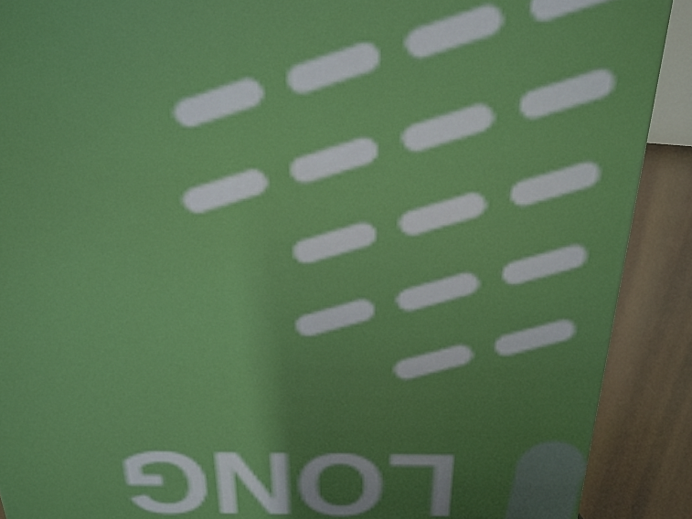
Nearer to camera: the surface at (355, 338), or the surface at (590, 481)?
Going with the surface at (355, 338).
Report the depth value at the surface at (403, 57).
The surface at (403, 57) sits about 0.069 m away.
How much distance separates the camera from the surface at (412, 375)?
0.084 m, roughly.
